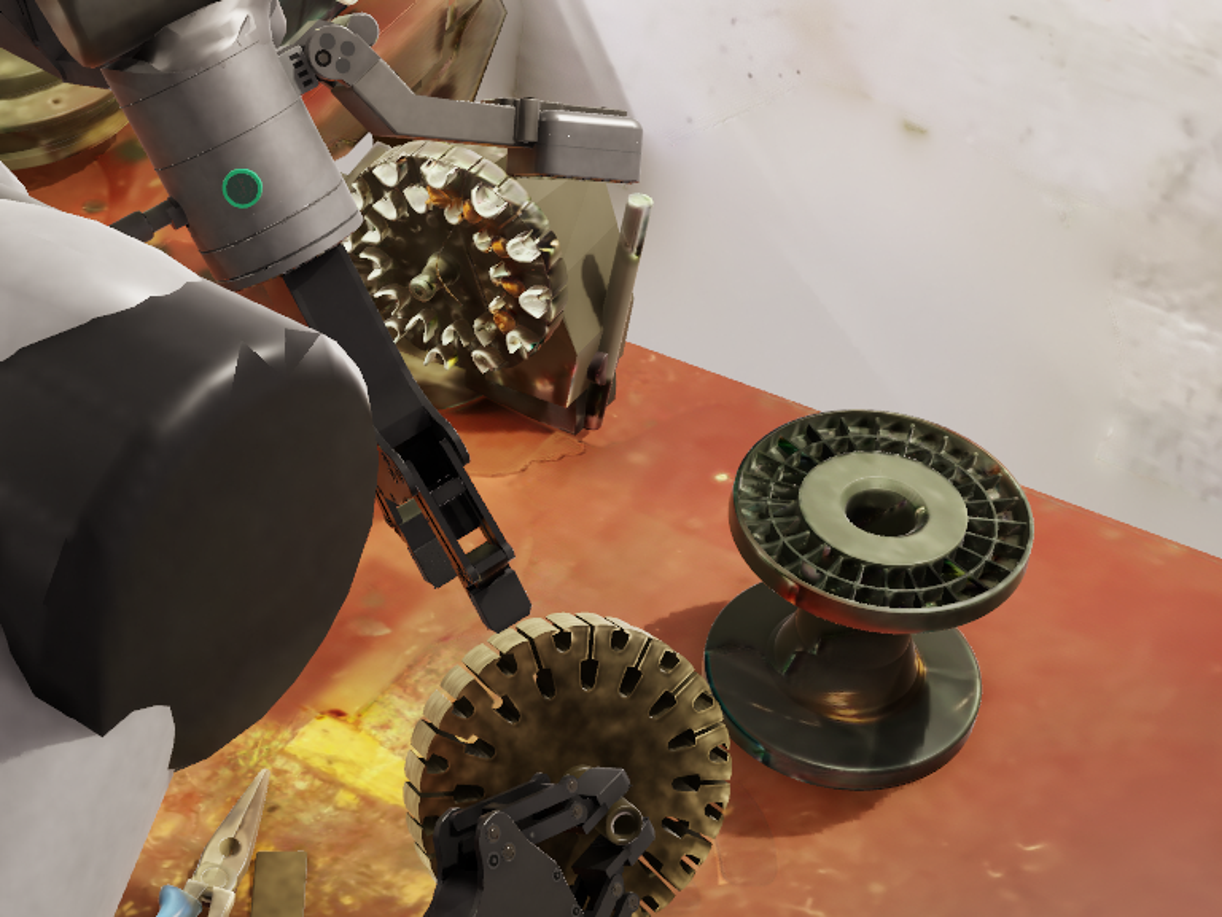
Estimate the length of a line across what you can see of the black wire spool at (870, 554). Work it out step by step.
Physical span ≈ 18.5 cm
Edges: (795, 779), (916, 417)
Span in pixels = √((916 - 795)² + (779 - 417)²) = 382 px
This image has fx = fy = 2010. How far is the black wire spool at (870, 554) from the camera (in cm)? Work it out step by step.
Distance from the camera = focal length × physical span / span in pixels = 2010 × 18.5 / 382 = 97.3 cm
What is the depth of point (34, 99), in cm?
125.3
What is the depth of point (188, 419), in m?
0.306
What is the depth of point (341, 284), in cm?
70.9
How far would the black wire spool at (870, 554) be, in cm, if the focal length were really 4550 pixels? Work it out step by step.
Distance from the camera = focal length × physical span / span in pixels = 4550 × 18.5 / 382 = 220.4 cm
